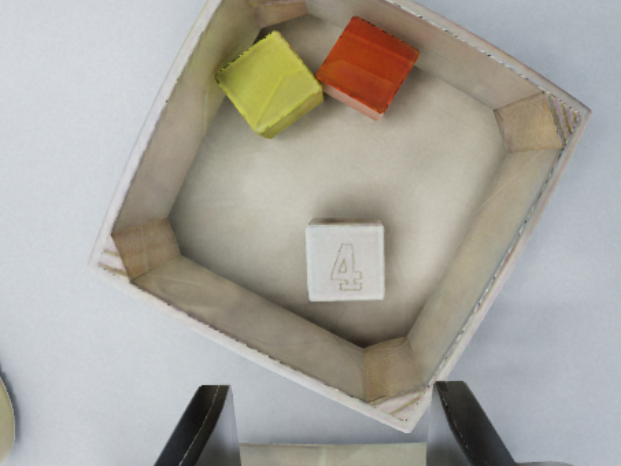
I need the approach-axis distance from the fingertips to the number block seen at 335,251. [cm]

9.5 centimetres

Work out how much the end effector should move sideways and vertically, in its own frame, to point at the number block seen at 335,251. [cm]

Right 0.1 centimetres; up 1.9 centimetres

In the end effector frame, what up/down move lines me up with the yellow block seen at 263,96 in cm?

Up 7.8 centimetres

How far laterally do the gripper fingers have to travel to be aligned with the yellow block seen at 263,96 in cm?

Left 2.6 centimetres

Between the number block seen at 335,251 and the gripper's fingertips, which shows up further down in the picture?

The gripper's fingertips

